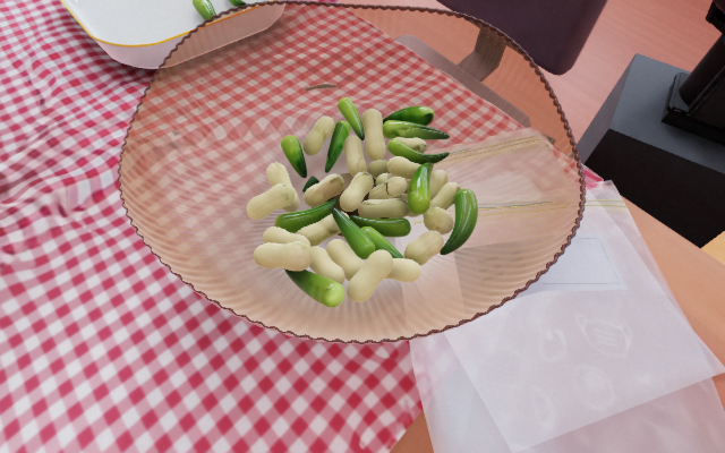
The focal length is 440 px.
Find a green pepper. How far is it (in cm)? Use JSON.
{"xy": [351, 234], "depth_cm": 28.8}
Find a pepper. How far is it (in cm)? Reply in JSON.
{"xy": [289, 145], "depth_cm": 33.3}
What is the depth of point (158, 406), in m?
0.25
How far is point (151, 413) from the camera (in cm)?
24.8
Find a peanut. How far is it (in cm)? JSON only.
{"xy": [280, 195], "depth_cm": 29.5}
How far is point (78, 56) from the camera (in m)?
0.41
